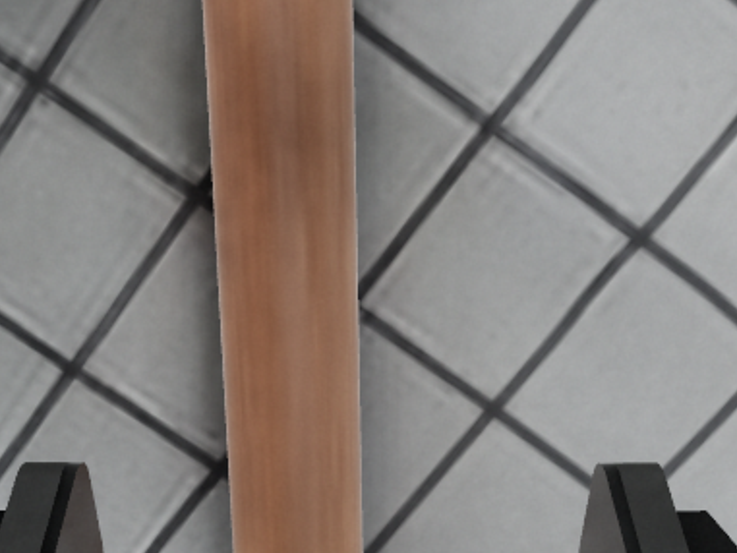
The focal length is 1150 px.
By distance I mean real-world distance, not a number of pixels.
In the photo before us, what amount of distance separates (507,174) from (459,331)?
34mm

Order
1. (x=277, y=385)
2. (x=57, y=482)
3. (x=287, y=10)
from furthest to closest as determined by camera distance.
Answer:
(x=277, y=385) > (x=287, y=10) > (x=57, y=482)

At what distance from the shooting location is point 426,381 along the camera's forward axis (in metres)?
0.244

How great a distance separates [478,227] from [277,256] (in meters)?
0.047

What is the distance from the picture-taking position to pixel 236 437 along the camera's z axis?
0.733 feet

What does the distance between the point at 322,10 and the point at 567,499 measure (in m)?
0.121

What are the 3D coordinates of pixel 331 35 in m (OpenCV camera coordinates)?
(-0.006, -0.042, 0.199)

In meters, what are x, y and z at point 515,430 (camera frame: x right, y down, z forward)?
(0.031, 0.033, 0.247)

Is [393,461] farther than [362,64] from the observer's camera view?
Yes

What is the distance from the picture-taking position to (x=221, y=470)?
0.250 m

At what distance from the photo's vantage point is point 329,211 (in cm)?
20.8

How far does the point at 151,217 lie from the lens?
0.233 metres

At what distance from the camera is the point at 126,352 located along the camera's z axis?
24.2cm

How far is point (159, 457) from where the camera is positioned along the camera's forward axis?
0.819ft

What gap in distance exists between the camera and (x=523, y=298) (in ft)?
0.780

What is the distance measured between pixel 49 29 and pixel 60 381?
0.074 m

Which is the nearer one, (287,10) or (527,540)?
(287,10)

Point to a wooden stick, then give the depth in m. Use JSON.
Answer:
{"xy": [291, 422], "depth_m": 0.217}
